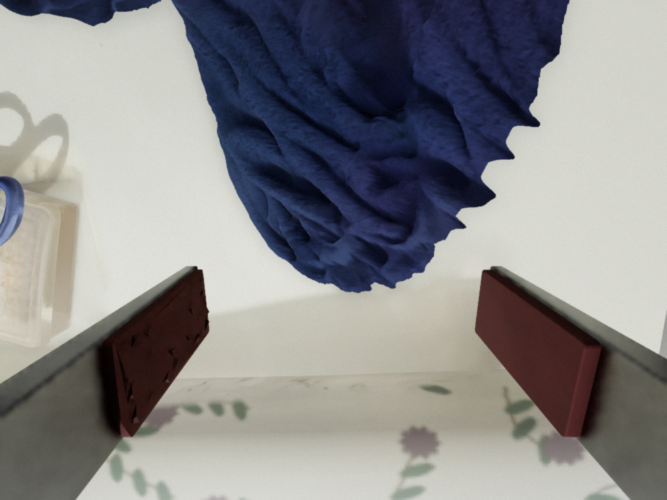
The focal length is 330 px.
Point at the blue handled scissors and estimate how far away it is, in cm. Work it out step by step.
Pixel: (15, 188)
Endpoints: (12, 177), (12, 236)
Size in the image = 236 - 177 = 59 px
Actual size ~ 4.4 cm
Depth = focal length * actual size / size in the image = 330 * 4.4 / 59 = 24.6 cm
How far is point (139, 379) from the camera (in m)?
0.066
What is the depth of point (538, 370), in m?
0.072
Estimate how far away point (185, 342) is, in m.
0.088
